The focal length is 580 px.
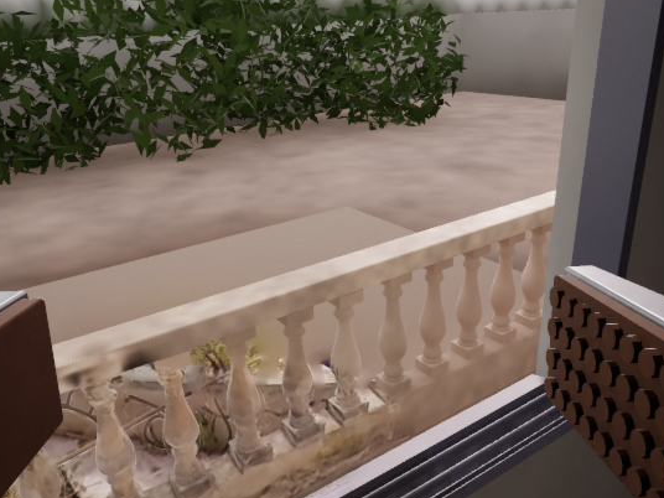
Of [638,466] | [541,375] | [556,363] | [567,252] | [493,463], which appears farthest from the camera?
[541,375]

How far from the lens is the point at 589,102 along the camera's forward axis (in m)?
0.875

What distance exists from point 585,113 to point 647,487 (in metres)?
0.918

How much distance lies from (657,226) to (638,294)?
0.948 m

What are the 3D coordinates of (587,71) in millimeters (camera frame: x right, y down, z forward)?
(374, -259, 865)

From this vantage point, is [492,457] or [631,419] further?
[492,457]

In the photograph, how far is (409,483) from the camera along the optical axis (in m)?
0.831

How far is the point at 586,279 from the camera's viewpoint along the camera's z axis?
8.2 cm

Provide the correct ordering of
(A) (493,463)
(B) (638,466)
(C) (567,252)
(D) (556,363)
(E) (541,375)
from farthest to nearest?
1. (E) (541,375)
2. (C) (567,252)
3. (A) (493,463)
4. (D) (556,363)
5. (B) (638,466)

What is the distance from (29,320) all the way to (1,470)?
20mm

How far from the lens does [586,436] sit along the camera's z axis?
0.252 ft

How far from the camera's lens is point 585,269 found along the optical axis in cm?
8.6

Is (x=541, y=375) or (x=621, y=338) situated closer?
(x=621, y=338)

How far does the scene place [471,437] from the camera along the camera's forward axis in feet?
2.912

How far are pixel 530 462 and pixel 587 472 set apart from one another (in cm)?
20.5

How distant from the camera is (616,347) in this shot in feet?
0.227

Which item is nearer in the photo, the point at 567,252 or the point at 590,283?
the point at 590,283

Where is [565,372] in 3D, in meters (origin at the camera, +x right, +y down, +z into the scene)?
(0.033, 0.018, 0.083)

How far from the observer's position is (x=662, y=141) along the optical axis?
837mm

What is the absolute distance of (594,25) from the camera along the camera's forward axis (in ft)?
2.762

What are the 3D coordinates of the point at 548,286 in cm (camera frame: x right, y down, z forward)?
(37.5, 6.6, 101.6)

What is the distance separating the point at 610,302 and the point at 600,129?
0.864 metres

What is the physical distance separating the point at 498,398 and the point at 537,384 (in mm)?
82
